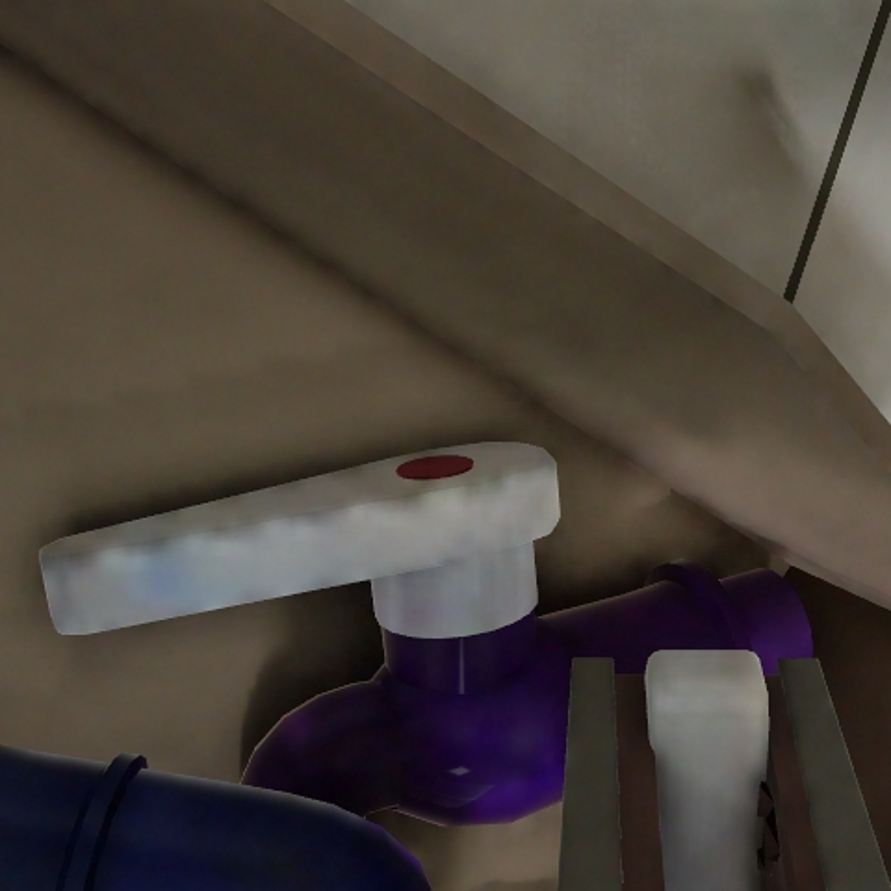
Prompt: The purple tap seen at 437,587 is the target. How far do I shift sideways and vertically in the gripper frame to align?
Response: It's 2.7 cm left and 1.2 cm down in the gripper's frame.

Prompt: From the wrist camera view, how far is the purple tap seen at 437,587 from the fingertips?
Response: 5.0 cm in a straight line.

